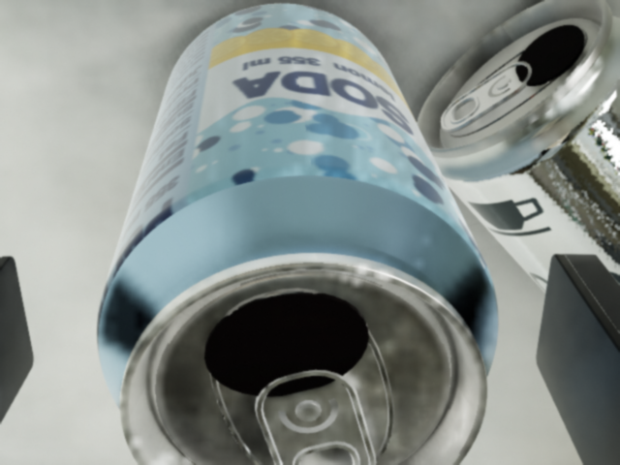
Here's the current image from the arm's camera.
how far away is the blue soda can near (263, 205) from pixel (439, 56) -> 12.3 centimetres
How far back from the lens is the blue soda can near (263, 205)? -> 10.3 centimetres
How far back from pixel (450, 164) is pixel (534, 427) along the optical axis? -> 9.8 centimetres
Give the depth of pixel (573, 329) relative to the camera. -> 10.8 centimetres
How far into the scene is pixel (439, 56), counting from the camera? -> 20.8 centimetres
